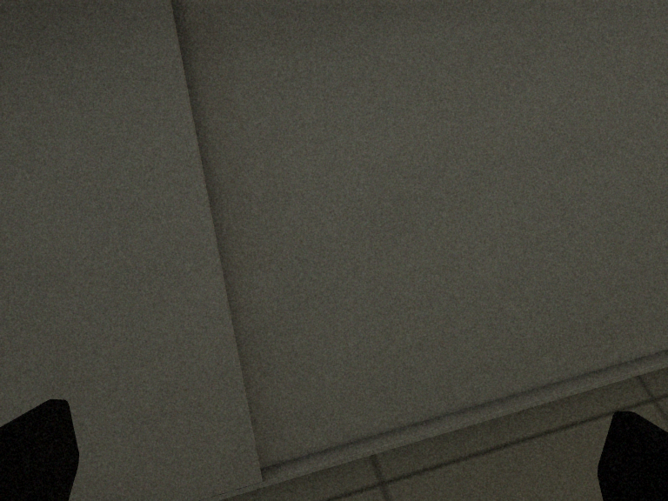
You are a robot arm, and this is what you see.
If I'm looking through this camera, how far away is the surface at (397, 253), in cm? 60.8 cm
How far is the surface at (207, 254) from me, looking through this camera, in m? 0.501 m
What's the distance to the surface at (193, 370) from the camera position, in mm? 622 mm
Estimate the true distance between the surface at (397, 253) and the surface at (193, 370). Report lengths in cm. 22.0 cm
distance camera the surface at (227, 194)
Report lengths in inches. 19.1 in
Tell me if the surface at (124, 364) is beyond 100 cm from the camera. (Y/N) N
